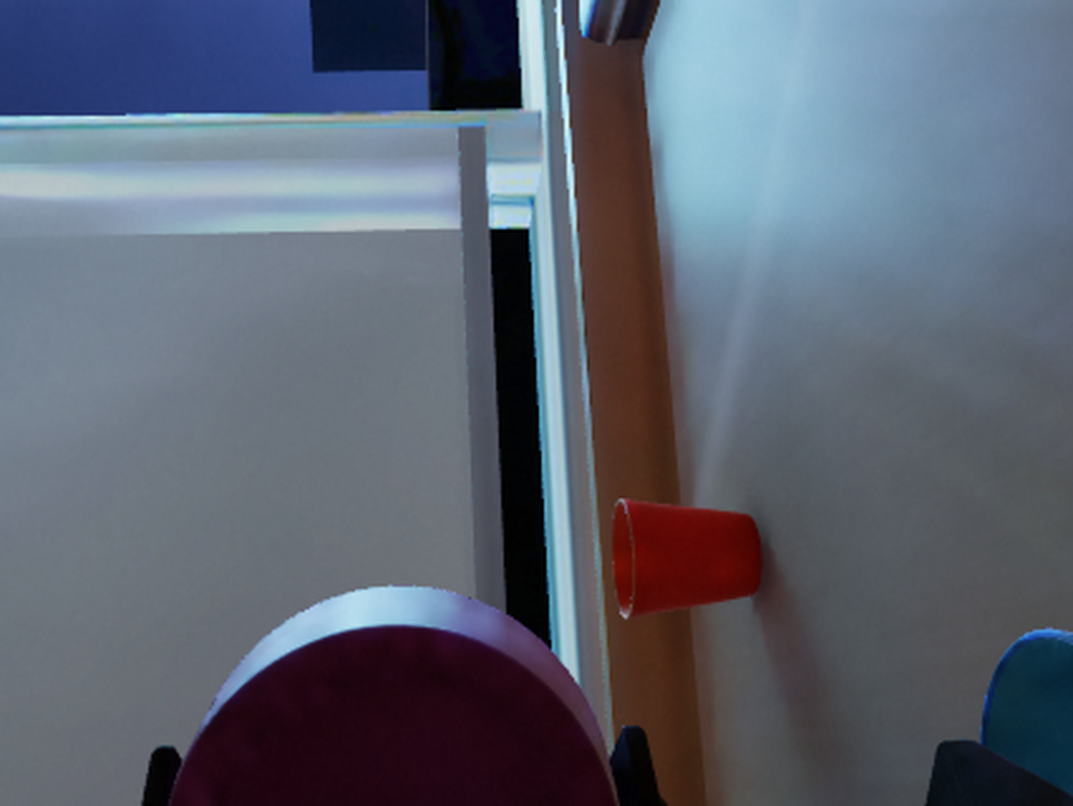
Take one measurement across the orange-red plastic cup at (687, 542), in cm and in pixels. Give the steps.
True span ≈ 6.2 cm
Edges: (687, 506), (687, 607)
Span in the image = 607 − 506 = 101 px
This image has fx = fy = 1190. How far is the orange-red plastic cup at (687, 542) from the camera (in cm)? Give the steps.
Depth = focal length × true span / span in the image = 1190 × 6.2 / 101 = 73.0 cm
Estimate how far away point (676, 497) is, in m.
0.979
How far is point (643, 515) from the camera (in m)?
0.741
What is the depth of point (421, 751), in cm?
13.6
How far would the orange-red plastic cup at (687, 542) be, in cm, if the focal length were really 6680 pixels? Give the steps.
Depth = focal length × true span / span in the image = 6680 × 6.2 / 101 = 410.1 cm
